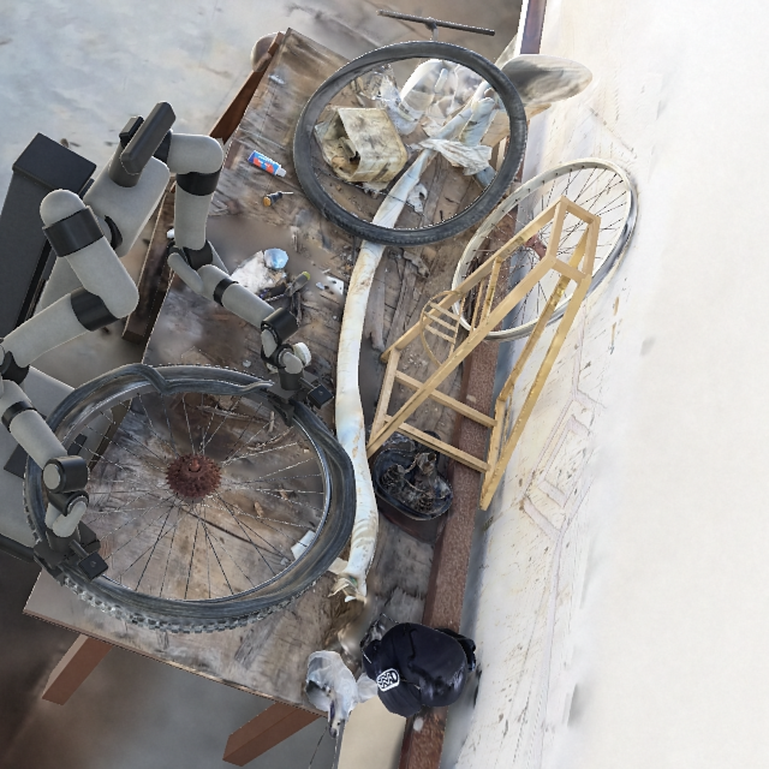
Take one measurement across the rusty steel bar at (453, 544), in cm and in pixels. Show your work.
Real size: about 8.8 cm
Edges: (435, 542), (470, 547)
Apparent size = sqrt((470 - 435)^2 + (547 - 542)^2) = 35 px
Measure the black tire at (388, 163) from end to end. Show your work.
Real size: about 67.1 cm
Edges: (331, 222), (490, 62)
Apparent size = sqrt((490 - 331)^2 + (222 - 62)^2) = 226 px
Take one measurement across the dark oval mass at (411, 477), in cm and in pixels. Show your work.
Real size: about 21.5 cm
Edges: (374, 460), (452, 497)
Apparent size = sqrt((452 - 374)^2 + (497 - 460)^2) = 86 px
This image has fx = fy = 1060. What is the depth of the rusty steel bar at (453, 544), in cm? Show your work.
Depth = focal length * real size / apparent size = 1060 * 8.8 / 35 = 266.5 cm
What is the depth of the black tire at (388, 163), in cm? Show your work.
Depth = focal length * real size / apparent size = 1060 * 67.1 / 226 = 314.7 cm
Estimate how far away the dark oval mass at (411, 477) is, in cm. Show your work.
Depth = focal length * real size / apparent size = 1060 * 21.5 / 86 = 265.0 cm
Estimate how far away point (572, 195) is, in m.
3.181
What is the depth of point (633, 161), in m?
2.882
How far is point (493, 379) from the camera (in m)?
2.915
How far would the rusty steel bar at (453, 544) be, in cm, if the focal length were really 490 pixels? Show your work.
Depth = focal length * real size / apparent size = 490 * 8.8 / 35 = 123.2 cm
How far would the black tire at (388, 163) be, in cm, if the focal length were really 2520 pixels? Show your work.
Depth = focal length * real size / apparent size = 2520 * 67.1 / 226 = 748.2 cm
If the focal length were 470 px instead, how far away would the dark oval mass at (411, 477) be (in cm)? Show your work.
Depth = focal length * real size / apparent size = 470 * 21.5 / 86 = 117.5 cm
